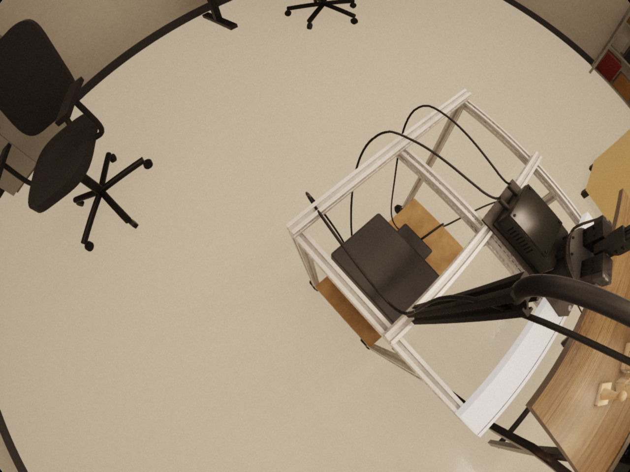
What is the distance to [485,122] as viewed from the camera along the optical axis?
1.586 feet

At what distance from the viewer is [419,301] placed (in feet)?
1.140

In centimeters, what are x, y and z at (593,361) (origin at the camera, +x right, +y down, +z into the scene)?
(51.2, 23.0, 26.5)

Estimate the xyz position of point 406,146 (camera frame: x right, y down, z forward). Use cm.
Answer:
(16.2, -16.0, 44.4)

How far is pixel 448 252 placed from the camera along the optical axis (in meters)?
0.903

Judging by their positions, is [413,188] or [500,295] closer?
[500,295]

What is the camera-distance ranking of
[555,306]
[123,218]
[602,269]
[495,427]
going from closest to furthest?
[602,269] < [555,306] < [495,427] < [123,218]

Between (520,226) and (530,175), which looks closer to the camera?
(520,226)

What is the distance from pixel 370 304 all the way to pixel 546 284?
11.23 inches

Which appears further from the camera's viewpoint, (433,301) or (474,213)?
(474,213)

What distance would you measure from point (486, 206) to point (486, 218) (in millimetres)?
946

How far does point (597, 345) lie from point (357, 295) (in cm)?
31.7

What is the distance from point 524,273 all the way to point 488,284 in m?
0.043

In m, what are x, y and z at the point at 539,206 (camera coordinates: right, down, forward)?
(0.361, -0.047, 0.329)

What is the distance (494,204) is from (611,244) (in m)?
0.212

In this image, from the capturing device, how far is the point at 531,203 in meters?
0.331

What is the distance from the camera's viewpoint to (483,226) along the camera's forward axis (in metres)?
0.376

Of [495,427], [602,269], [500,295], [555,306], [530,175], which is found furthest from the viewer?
[495,427]

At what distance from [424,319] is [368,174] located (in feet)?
0.781

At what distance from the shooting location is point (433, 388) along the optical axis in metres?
0.323

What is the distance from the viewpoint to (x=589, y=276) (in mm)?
237

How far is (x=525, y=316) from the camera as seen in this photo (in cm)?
11.8

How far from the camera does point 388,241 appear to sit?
0.619 meters
